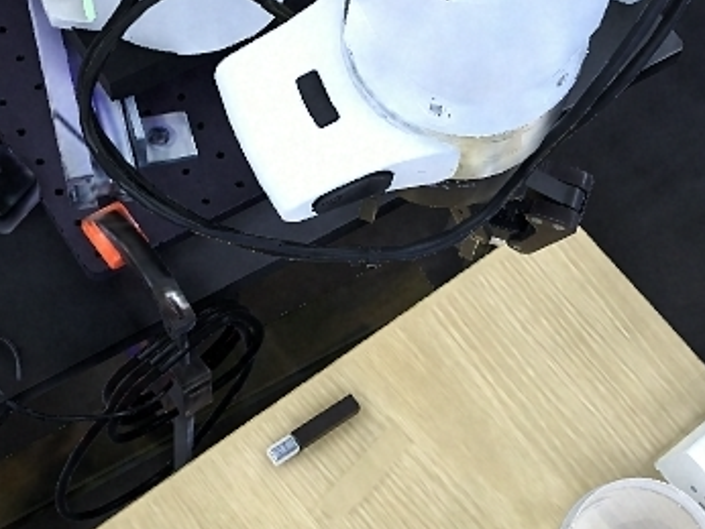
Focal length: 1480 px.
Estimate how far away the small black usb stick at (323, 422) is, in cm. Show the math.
Physical size ≈ 6.1 cm
Endpoints: (271, 458), (356, 401)
Apparent size = √((356 − 271)² + (458 − 401)²) = 102 px
Depth = focal length × physical size ÷ apparent size = 1480 × 6.1 ÷ 102 = 88.5 cm
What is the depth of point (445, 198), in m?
0.600
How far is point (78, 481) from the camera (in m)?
1.567
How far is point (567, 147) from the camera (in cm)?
188.6
